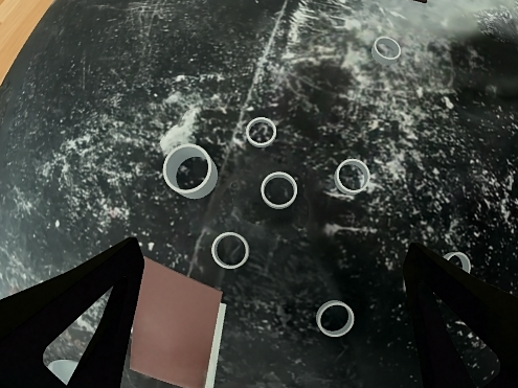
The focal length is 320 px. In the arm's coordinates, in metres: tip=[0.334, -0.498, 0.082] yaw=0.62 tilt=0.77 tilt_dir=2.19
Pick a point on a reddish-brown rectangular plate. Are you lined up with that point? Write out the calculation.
Reddish-brown rectangular plate: at (194, 335)
Spot straight below the gripper: (273, 254)
Offset right in the picture: about -0.045 m
Offset up in the picture: about -0.050 m
Picture right, in the arm's axes = (cos(yaw), sin(yaw)) = (cos(0.62), sin(0.62)) = (0.814, 0.581)
Picture up, in the arm's axes = (-sin(yaw), cos(yaw)) = (-0.581, 0.814)
Move = offset right * picture right + offset up * picture up = -0.045 * (0.814, 0.581) + (-0.050) * (-0.581, 0.814) = (-0.008, -0.067) m
New position = tip + move = (0.334, -0.498) + (-0.008, -0.067) = (0.326, -0.565) m
Distance to move = sqrt((-0.008)^2 + (-0.067)^2) = 0.067 m
Lined up (within 0.02 m)? 0.067 >= 0.02, so no
